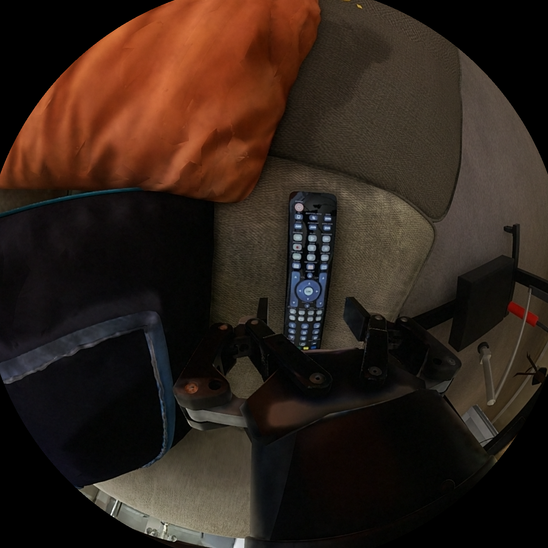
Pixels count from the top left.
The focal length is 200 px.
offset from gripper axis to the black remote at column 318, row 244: Right 1.6 cm / up 4.6 cm
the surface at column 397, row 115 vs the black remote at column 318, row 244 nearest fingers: The black remote
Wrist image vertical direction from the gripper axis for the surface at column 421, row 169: Up
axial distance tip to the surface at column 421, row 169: 6.4 cm
